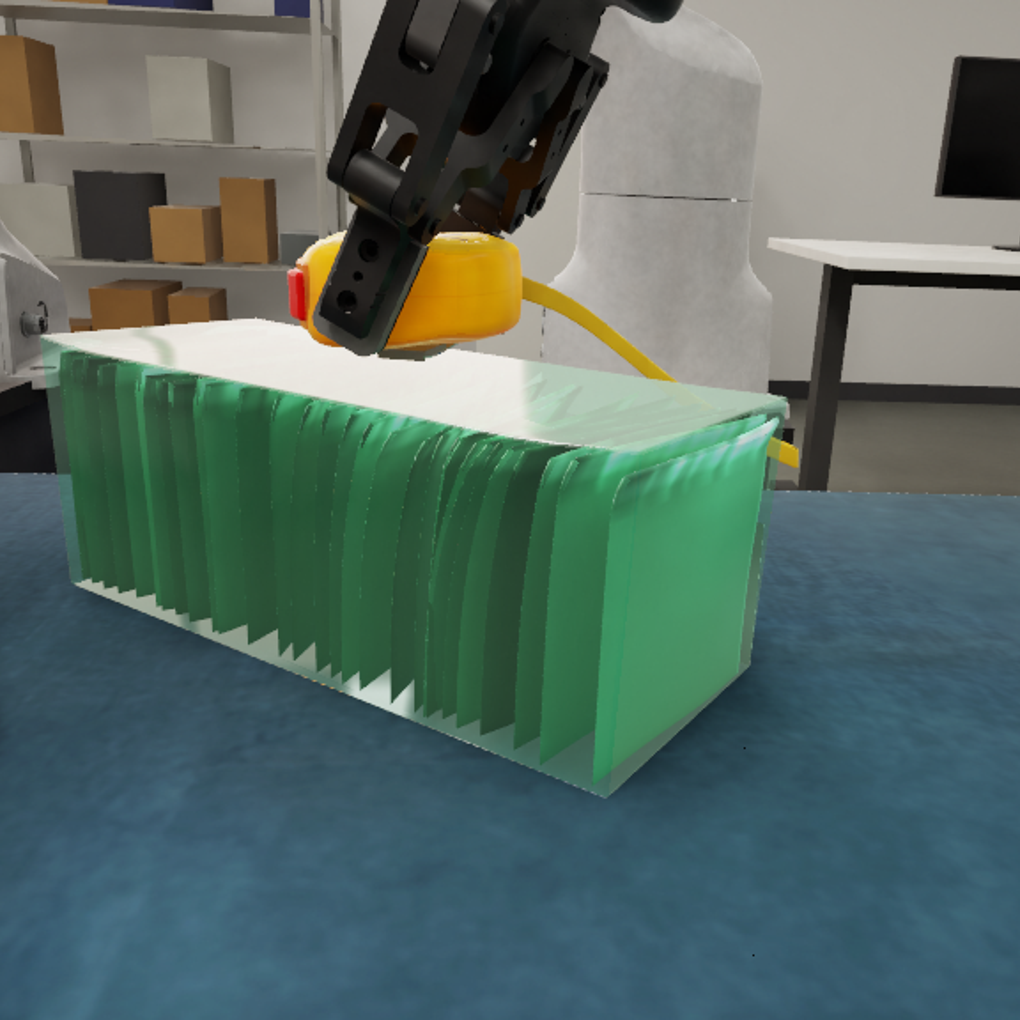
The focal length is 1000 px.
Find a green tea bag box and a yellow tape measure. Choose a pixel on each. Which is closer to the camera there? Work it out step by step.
Green tea bag box: pixel (553, 491), depth ≈ 24.8 cm
Yellow tape measure: pixel (471, 266), depth ≈ 30.4 cm
Depths: 24.8 < 30.4
Answer: green tea bag box
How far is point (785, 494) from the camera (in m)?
0.54
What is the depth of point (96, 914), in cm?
21.7
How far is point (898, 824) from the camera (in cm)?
26.0
